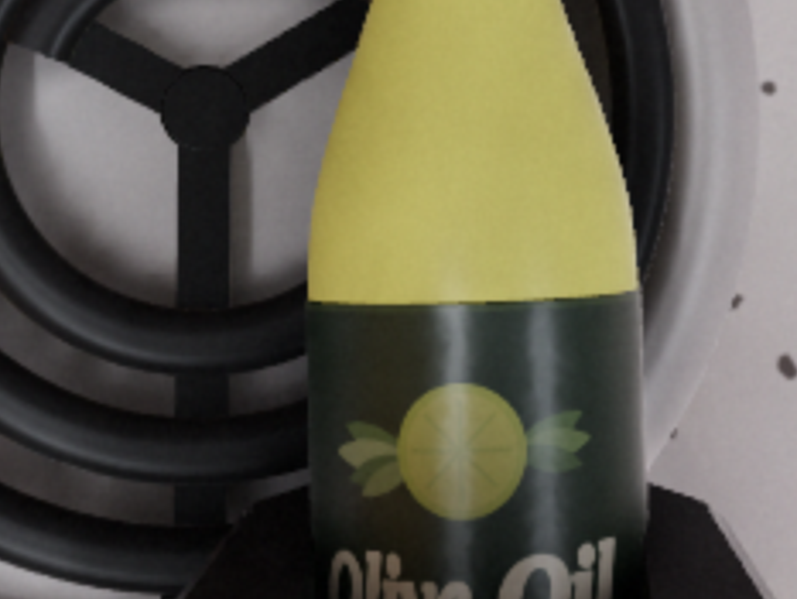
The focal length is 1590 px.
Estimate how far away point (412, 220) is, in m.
0.143
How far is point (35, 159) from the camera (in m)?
0.181
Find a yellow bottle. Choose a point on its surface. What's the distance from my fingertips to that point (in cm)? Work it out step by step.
Where the fingertips would meet: at (483, 581), depth ≈ 16.8 cm
Yellow bottle: at (456, 480), depth ≈ 14.1 cm
Forward = object depth − fingertip depth = 14.1 − 16.8 = -2.7 cm
Right of the fingertips ≈ -0.2 cm
Down from the fingertips ≈ -1.7 cm
Total distance = √(forward² + right² + down²) = √((-2.7)² + (-0.2)² + (-1.7)²) = 3.2 cm
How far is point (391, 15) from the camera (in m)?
0.151
